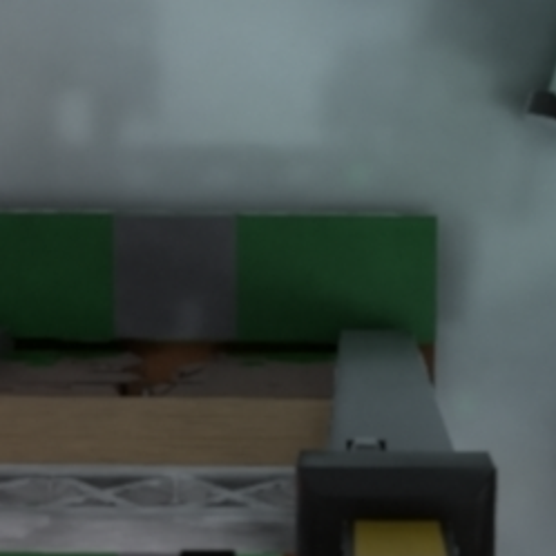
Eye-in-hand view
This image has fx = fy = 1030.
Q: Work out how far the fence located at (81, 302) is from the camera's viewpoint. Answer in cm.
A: Roughly 38 cm.
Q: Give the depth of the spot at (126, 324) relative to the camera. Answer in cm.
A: Roughly 38 cm.
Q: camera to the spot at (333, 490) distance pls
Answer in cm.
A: Roughly 18 cm.
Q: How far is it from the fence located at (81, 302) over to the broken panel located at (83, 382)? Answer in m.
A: Roughly 0.06 m.
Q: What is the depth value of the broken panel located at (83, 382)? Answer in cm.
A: Roughly 33 cm.
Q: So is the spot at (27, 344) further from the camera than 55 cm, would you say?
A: Nope.
